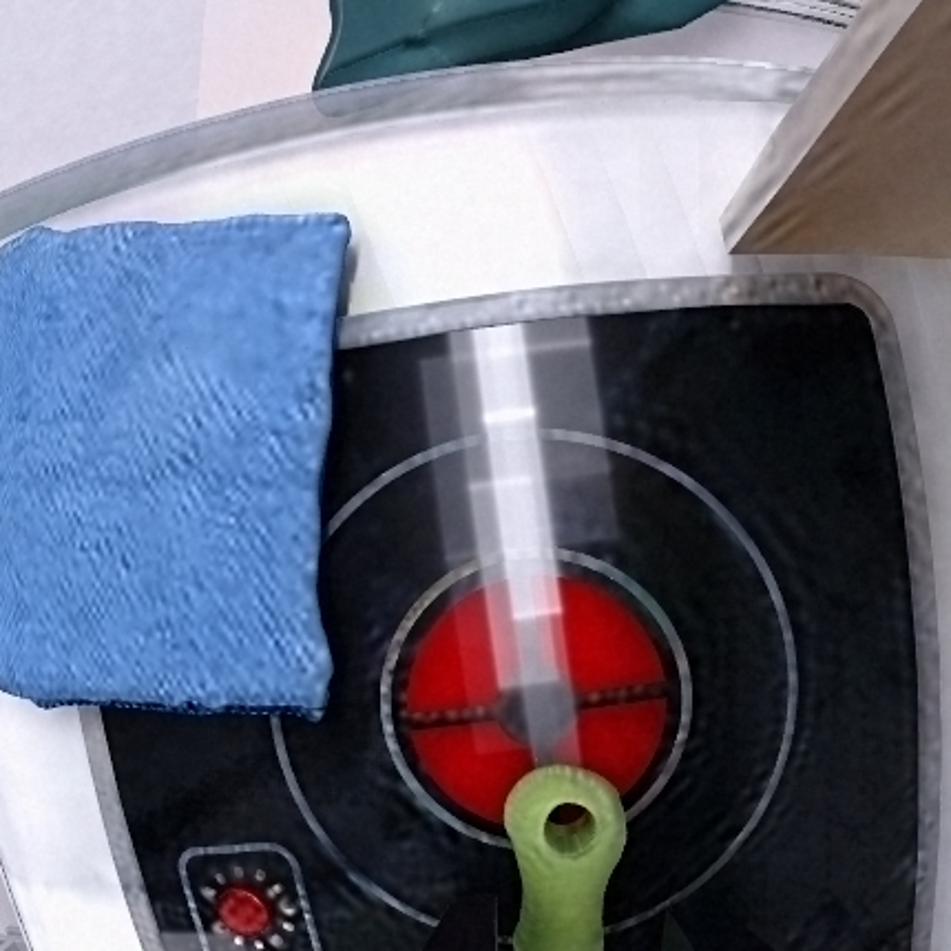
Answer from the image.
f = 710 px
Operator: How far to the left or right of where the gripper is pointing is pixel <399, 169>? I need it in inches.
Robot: Left: 1.5 in
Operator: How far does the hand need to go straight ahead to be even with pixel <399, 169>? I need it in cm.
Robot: 1.8 cm
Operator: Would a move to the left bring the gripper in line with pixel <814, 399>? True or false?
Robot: False
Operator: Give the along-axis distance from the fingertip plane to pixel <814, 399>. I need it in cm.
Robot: 1.6 cm
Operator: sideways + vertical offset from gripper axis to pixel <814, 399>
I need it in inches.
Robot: Right: 1.9 in, then up: 4.2 in
